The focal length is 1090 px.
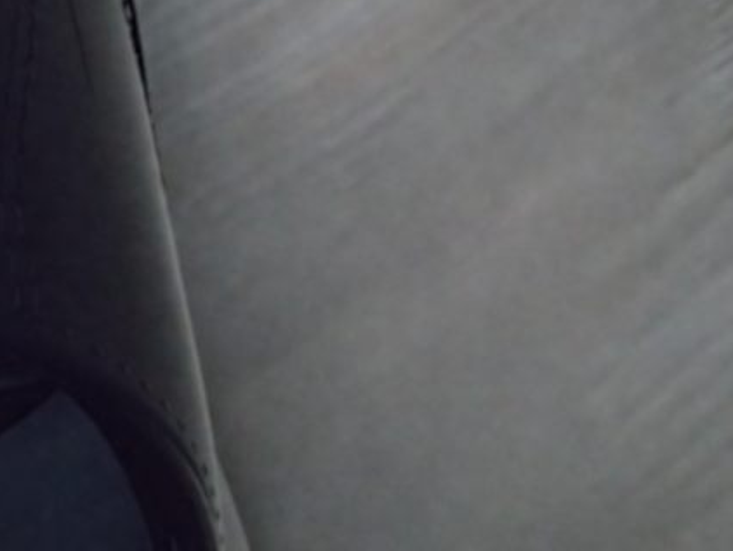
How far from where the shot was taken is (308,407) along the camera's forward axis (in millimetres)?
176

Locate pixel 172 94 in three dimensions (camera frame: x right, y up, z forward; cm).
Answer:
(-3.0, 2.8, 16.4)

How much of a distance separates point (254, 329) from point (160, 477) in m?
0.091

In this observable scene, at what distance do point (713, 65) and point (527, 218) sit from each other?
3.7 centimetres

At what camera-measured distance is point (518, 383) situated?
17.9 centimetres

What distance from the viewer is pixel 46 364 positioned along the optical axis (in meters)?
0.072

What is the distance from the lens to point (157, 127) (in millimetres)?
164

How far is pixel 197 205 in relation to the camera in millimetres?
167

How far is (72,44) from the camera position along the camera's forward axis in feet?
0.271

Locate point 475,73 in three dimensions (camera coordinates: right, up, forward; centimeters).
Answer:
(1.6, 3.1, 16.9)

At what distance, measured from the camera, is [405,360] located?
176 mm

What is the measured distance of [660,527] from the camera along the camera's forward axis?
187 millimetres

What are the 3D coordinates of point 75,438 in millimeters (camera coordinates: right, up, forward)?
(-36, -20, 133)

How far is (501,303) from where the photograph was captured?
17.6cm
